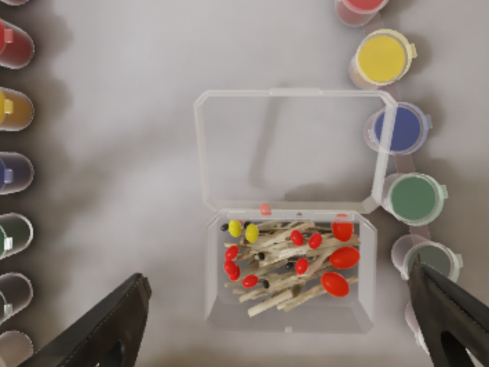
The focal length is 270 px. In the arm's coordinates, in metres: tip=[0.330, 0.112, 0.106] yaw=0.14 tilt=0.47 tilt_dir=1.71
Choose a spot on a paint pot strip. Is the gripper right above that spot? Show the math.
Paint pot strip: at (408, 200)
Spot straight below the gripper: (277, 248)
Offset right in the image ≈ 0.057 m
Offset up in the image ≈ 0.022 m
Image right, in the arm's axes = (cos(yaw), sin(yaw)) = (cos(0.14), sin(0.14)) = (0.990, 0.140)
Image up, in the arm's axes = (-sin(yaw), cos(yaw)) = (-0.140, 0.990)
Move = offset right × image right + offset up × image up = 0.057 × (0.990, 0.140) + 0.022 × (-0.140, 0.990) = (0.053, 0.030) m
Goal = tip + move = (0.330, 0.112) + (0.053, 0.030) = (0.383, 0.142) m
Distance to move = √(0.053² + 0.030²) = 0.061 m
Lined up (within 0.02 m)? 0.061 ≥ 0.02, so no
